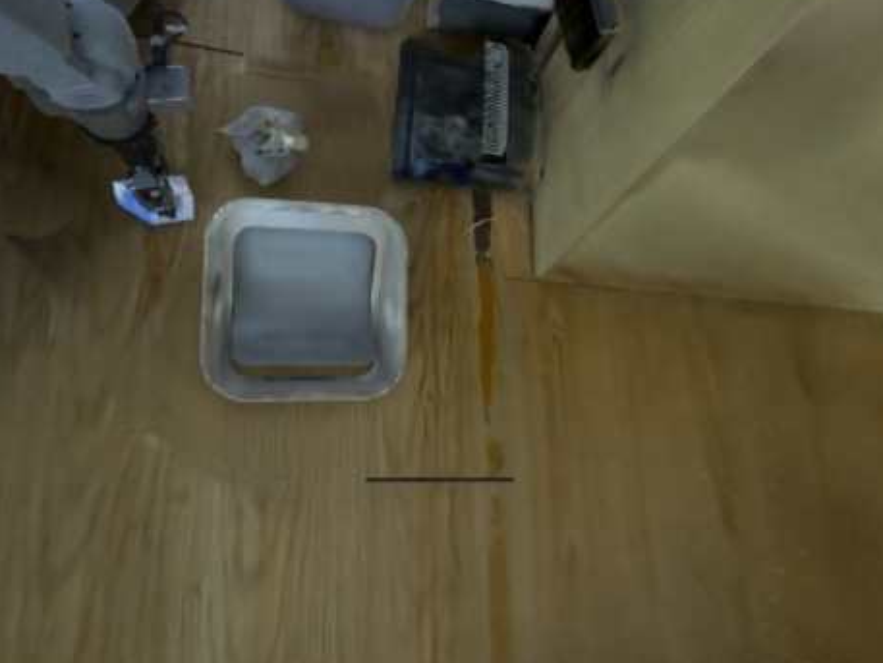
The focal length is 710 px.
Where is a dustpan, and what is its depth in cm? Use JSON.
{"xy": [453, 126], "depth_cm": 114.1}
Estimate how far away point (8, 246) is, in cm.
86.7
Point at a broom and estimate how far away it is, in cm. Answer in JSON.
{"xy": [598, 22], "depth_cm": 80.2}
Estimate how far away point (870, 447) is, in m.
1.207
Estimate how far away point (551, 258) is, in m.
1.064
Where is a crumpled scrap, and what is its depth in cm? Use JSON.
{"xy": [275, 155], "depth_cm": 95.3}
